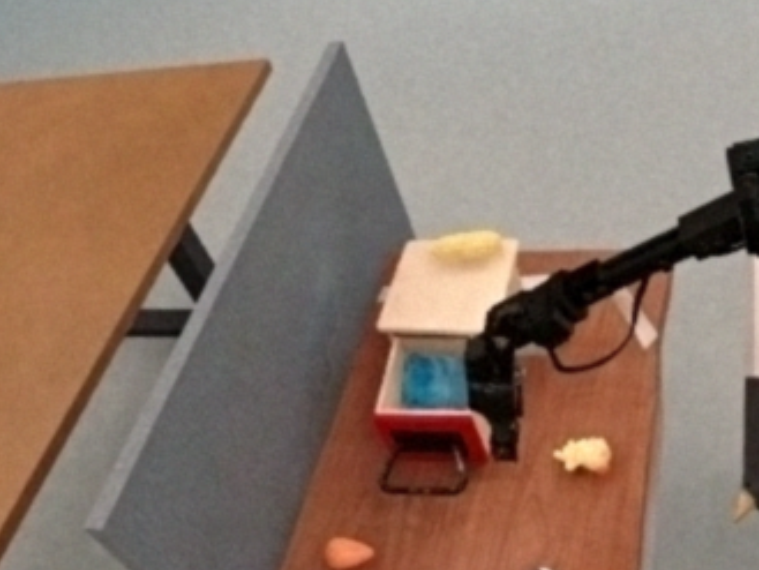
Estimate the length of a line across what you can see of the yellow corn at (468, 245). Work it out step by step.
Real size ~ 9.3 cm
Opposite edges: (429, 249), (502, 242)
Size in pixels = sqrt((502 - 429)**2 + (249 - 242)**2) = 73 px
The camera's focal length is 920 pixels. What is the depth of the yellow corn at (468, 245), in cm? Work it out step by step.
Depth = focal length * real size / size in pixels = 920 * 9.3 / 73 = 117.2 cm
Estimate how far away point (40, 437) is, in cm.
126.3
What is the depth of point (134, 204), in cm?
158.4
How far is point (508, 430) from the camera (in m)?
0.886
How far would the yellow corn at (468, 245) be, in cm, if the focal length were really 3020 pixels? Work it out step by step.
Depth = focal length * real size / size in pixels = 3020 * 9.3 / 73 = 384.7 cm
